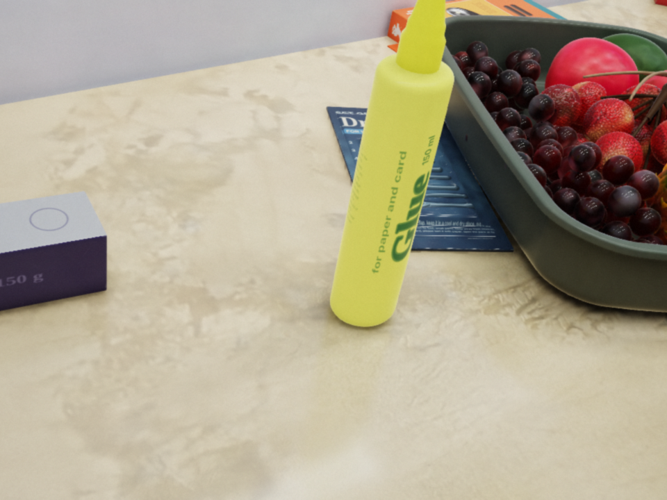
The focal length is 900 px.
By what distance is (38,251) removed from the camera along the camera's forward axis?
1.662ft

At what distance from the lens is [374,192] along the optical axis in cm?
49.9

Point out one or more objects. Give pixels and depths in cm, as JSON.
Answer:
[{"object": "yellow glue bottle", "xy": [376, 270], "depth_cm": 52.9}]

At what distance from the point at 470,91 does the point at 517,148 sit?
59 mm

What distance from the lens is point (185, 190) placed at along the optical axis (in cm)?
64.9

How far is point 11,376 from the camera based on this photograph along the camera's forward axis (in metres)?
0.483

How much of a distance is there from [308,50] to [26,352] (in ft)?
1.544

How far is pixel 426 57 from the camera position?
1.507 ft

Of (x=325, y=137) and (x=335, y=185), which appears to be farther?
(x=325, y=137)

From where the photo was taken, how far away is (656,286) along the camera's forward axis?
587 millimetres

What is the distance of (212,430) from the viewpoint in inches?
18.70

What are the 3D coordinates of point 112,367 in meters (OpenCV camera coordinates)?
(-0.124, 0.065, 0.500)

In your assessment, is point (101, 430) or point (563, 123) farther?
point (563, 123)

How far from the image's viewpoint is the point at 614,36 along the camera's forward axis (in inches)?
32.42

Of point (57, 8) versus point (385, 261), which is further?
point (57, 8)

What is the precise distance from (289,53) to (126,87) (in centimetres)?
17.5

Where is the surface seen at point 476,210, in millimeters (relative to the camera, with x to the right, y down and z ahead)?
(107, -30, 678)

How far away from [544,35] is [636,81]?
0.379 feet
